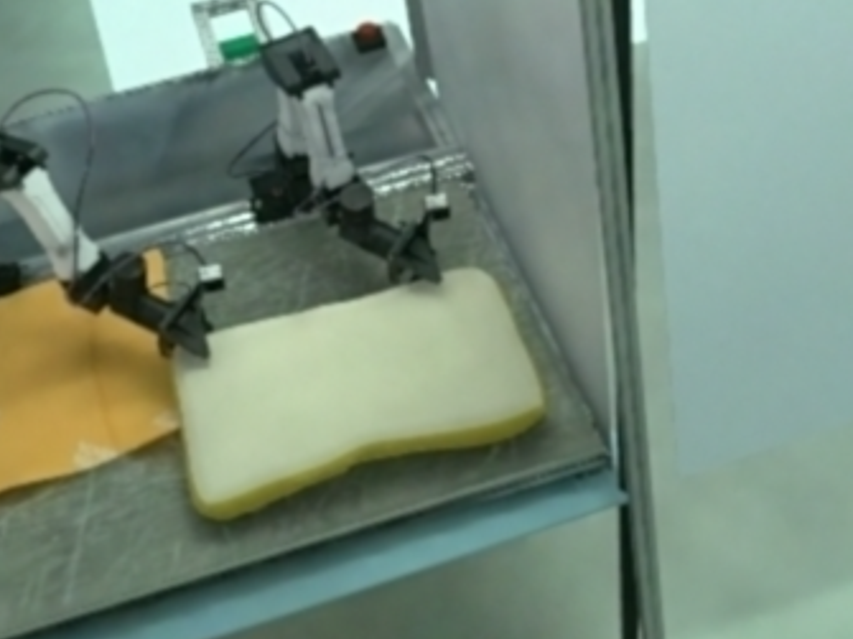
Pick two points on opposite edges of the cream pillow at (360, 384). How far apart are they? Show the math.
Actual size: about 52.3 cm
Endpoints: (181, 437), (521, 338)
Apparent size = sqrt((521 - 181)^2 + (437 - 338)^2) = 354 px
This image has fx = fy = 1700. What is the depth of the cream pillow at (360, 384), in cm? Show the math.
Depth = focal length * actual size / apparent size = 1700 * 52.3 / 354 = 251.2 cm
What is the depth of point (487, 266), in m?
2.823
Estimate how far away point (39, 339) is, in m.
2.798
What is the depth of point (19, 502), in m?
2.515
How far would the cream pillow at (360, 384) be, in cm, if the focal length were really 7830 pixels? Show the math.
Depth = focal length * actual size / apparent size = 7830 * 52.3 / 354 = 1156.8 cm
